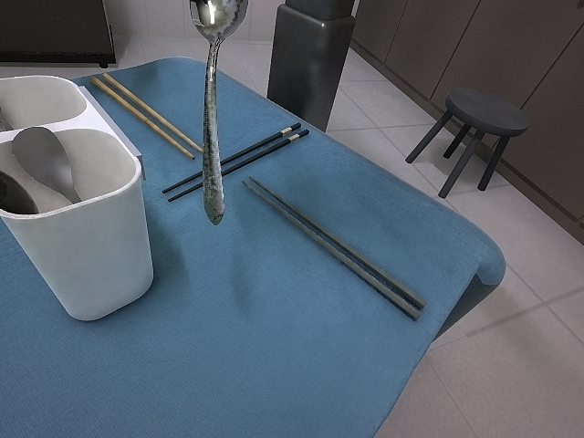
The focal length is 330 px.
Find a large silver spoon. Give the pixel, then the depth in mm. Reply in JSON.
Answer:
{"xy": [212, 12], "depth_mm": 206}

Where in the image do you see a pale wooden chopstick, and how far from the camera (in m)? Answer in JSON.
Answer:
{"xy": [117, 85], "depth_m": 0.491}

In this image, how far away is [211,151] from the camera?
7.56 inches

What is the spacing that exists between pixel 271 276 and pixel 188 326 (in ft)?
0.28

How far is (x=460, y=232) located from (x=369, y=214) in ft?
0.38

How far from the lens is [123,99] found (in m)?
0.47

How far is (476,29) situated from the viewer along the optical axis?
1.51 m

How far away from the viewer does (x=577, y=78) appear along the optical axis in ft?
3.93

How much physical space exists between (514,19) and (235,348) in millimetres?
1730

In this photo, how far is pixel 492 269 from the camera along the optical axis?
39.6 centimetres

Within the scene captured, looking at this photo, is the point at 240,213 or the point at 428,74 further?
the point at 428,74

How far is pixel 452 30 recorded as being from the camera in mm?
1620

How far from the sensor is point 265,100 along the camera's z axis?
0.56m

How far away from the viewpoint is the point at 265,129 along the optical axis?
1.609ft

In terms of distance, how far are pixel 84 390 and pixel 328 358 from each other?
0.18 meters

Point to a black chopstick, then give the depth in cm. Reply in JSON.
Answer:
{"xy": [261, 154], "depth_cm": 43.6}

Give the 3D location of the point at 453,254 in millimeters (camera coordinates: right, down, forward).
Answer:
(187, 41, 378)

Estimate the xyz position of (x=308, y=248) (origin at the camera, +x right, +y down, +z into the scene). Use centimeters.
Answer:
(1.8, 3.1, 34.6)

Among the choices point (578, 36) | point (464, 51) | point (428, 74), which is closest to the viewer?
point (578, 36)

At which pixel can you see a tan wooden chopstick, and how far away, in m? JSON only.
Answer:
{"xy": [189, 154], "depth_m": 0.411}

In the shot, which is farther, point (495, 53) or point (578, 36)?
point (495, 53)

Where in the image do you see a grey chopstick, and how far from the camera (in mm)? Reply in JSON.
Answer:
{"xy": [412, 297], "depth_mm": 318}
